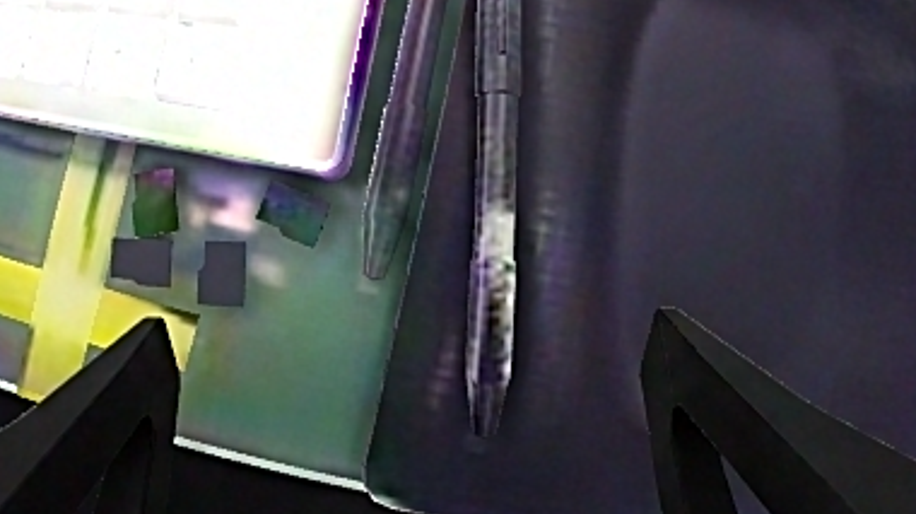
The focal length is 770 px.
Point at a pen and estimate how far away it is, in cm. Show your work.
Pixel: (492, 215)
Opposite edges: (484, 438), (501, 94)
Apparent size = sqrt((501 - 484)^2 + (438 - 94)^2) = 344 px
Real size ≈ 7.5 cm
Distance = focal length * real size / apparent size = 770 * 7.5 / 344 = 16.8 cm
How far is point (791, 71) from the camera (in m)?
0.175
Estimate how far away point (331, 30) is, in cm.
16.2
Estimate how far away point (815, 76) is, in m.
0.175
